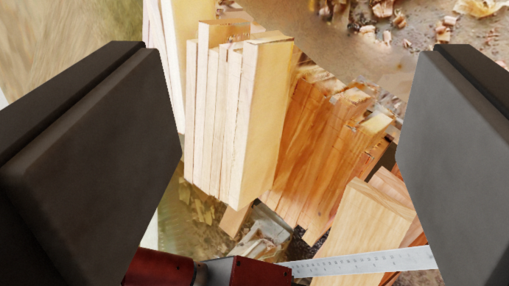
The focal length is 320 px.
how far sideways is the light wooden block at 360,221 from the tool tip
right: 7.6 centimetres
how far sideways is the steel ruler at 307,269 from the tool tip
right: 2.1 centimetres
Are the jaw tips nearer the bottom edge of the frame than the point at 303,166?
no
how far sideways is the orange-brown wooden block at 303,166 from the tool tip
right: 1.4 centimetres
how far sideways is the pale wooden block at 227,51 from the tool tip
left: 8.2 centimetres
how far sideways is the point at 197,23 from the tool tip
left: 14.4 centimetres
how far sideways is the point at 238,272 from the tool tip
left: 5.8 centimetres
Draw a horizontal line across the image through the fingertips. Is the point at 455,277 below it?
yes
